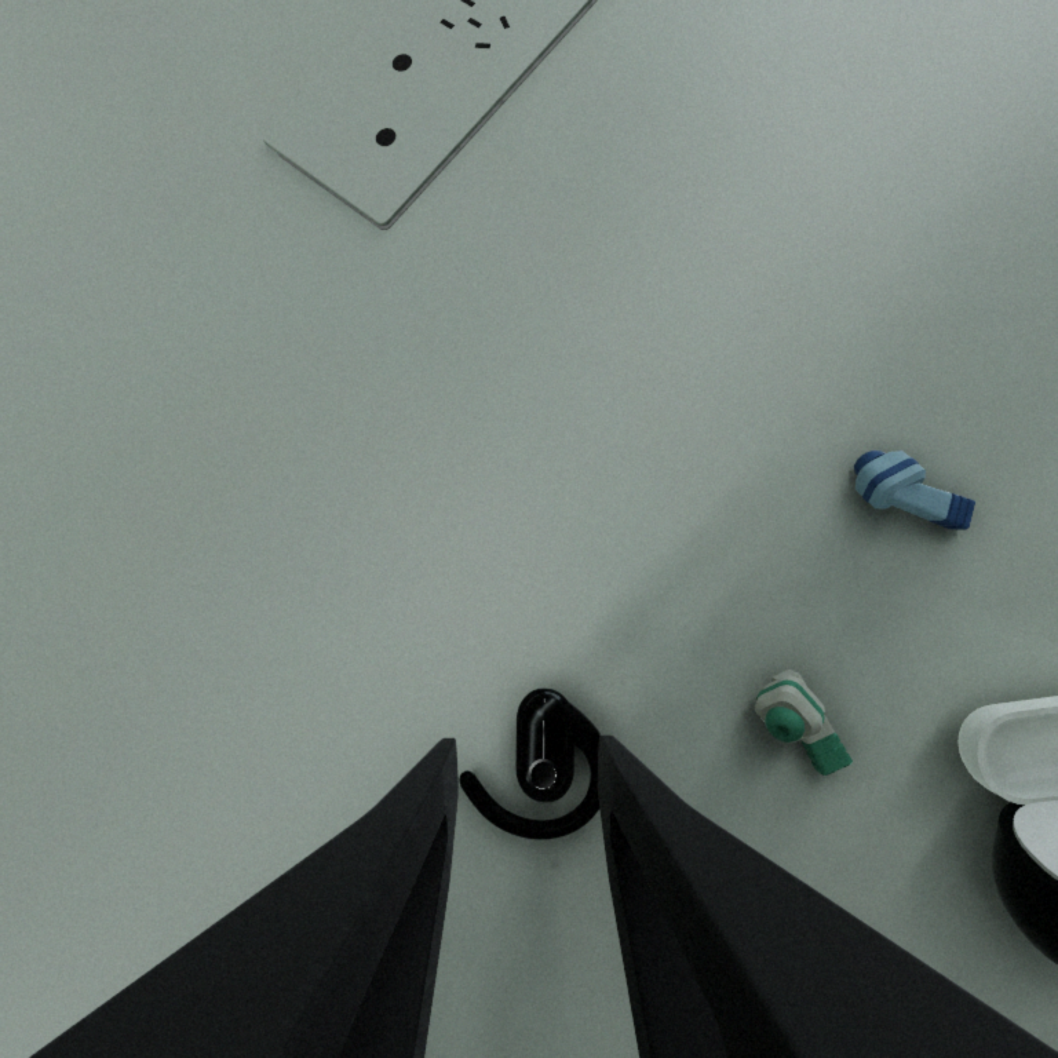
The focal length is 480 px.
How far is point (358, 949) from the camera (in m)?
0.05
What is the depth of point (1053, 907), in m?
0.10
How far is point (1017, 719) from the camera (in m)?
0.12
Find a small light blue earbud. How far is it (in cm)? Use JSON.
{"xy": [907, 488], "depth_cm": 13.4}
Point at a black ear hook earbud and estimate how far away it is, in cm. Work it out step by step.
Pixel: (548, 758)
Endpoints: (500, 828), (589, 719)
Size in the image = sqrt((589 - 500)^2 + (828 - 719)^2) = 141 px
Real size: about 3.9 cm
Distance from the camera = focal length * real size / size in the image = 480 * 3.9 / 141 = 13.3 cm
